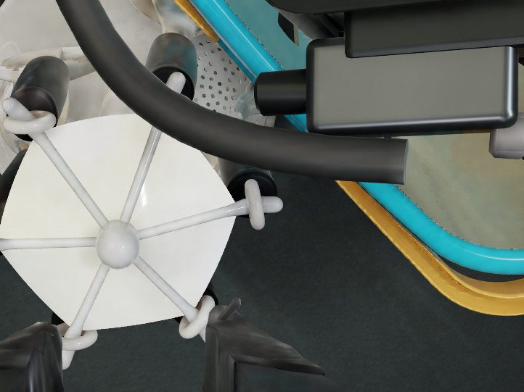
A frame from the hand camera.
Along the gripper's own up/down axis, how far is the spot at (175, 79) from the gripper's pointing line? A rough figure will do. Answer in a sentence. To line the gripper up with the spot at (175, 79) in its own frame, it must move 4cm up.
whats the distance to the spot at (150, 38) from the gripper fingers
A rough figure will do. Tell me briefly. Straight-line range from the fingertips to the spot at (150, 38): 25cm.
How much further along its pointing direction must the tool tip go to reach the level of the spot at (175, 79)? A rough figure will do. Answer in a sentence. Counting only the direction the gripper points, the spot at (175, 79) is ahead of the jaw tips by 6cm.
Could you work out how far sideways the hand must move to line up with the spot at (175, 79)? A rough figure will do. Answer in a sentence. Taken left-right from the claw, the spot at (175, 79) is located 1cm right.
